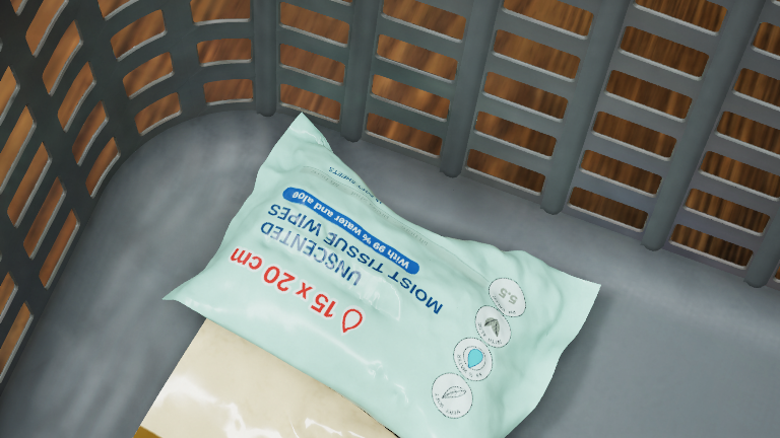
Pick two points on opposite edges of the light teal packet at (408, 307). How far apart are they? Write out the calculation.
Real span ≈ 11.4 cm
Opposite edges: (239, 210), (546, 387)
Span in the image = √((546 − 239)² + (387 − 210)²) = 354 px
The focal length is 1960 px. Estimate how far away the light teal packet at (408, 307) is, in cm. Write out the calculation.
Depth = focal length × real span ÷ span in the image = 1960 × 11.4 ÷ 354 = 63.1 cm
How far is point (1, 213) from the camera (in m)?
0.575
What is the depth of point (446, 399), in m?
0.607
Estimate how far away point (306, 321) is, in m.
0.608
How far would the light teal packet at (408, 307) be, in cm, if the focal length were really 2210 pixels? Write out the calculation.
Depth = focal length × real span ÷ span in the image = 2210 × 11.4 ÷ 354 = 71.2 cm
